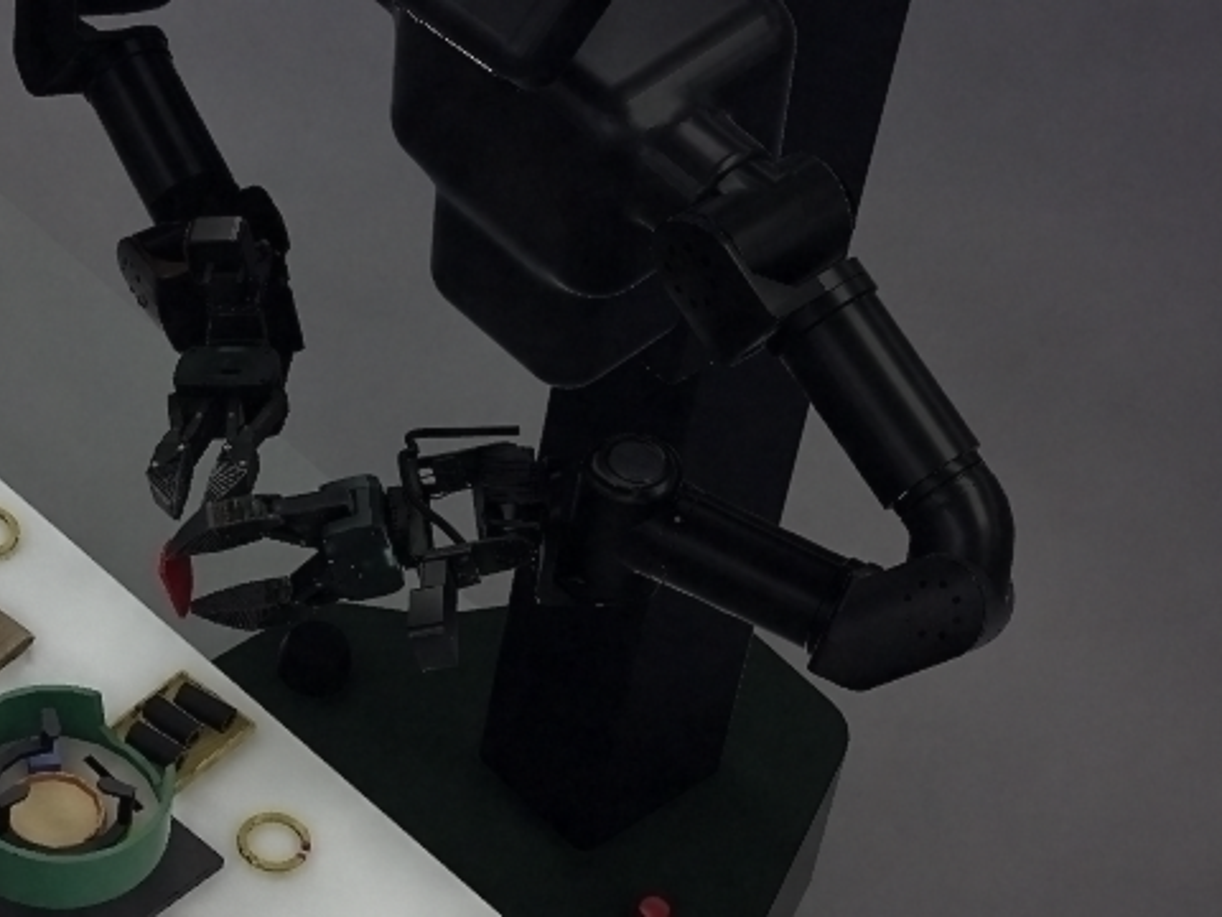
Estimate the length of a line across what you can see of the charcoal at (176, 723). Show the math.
True size ≈ 4.9 cm
Edges: (147, 702), (198, 739)
Apparent size = √((198 − 147)² + (739 − 702)²) = 63 px
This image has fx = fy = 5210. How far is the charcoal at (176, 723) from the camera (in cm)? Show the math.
Distance = focal length × true size ÷ apparent size = 5210 × 4.9 ÷ 63 = 405.2 cm
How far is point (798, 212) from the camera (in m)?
3.793
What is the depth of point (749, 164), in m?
3.814
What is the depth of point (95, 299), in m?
5.540
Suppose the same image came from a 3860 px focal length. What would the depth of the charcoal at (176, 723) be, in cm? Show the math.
Distance = focal length × true size ÷ apparent size = 3860 × 4.9 ÷ 63 = 300.2 cm
